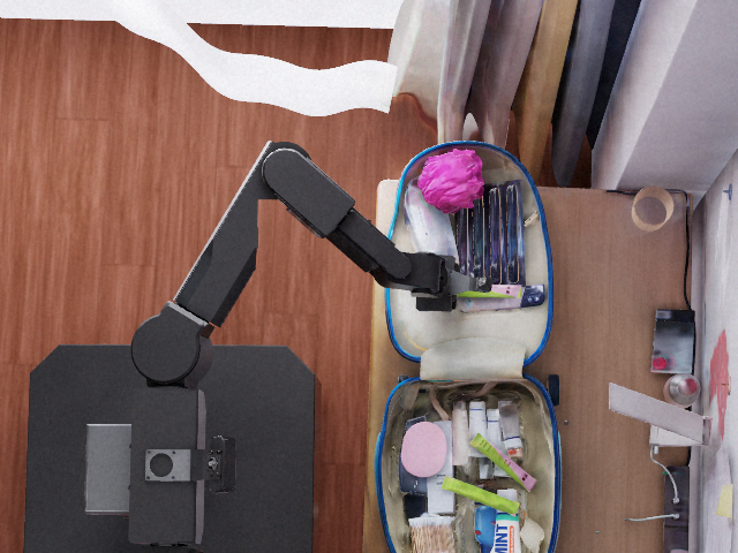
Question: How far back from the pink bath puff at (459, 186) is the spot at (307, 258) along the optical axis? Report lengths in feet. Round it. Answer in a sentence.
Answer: I'd say 3 ft.

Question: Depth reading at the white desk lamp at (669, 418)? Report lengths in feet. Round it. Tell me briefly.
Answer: Depth: 11 ft.

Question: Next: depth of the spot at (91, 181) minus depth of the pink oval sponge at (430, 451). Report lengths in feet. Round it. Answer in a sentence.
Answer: The spot at (91, 181) sits 3 ft further back.

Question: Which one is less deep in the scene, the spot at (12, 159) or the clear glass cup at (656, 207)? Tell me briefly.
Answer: Going with the clear glass cup at (656, 207).

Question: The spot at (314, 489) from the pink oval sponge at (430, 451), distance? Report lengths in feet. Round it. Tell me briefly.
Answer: 2 ft

